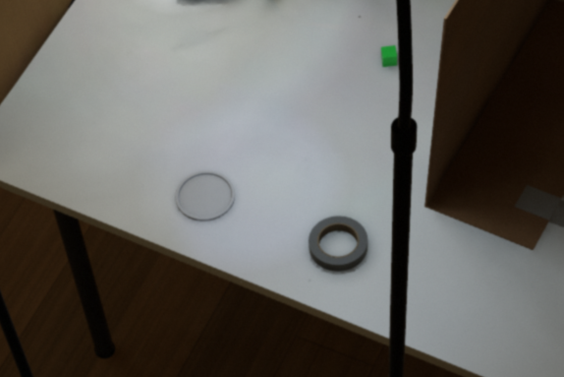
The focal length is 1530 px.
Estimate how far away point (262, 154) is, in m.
2.594
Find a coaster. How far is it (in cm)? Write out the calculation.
Pixel: (205, 197)
Edges: (174, 196), (234, 196)
Apparent size = 234 - 174 = 60 px
Actual size ≈ 10.0 cm
Depth = focal length · actual size / apparent size = 1530 · 10.0 / 60 = 255.0 cm
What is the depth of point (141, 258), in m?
3.400
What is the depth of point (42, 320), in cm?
334.1
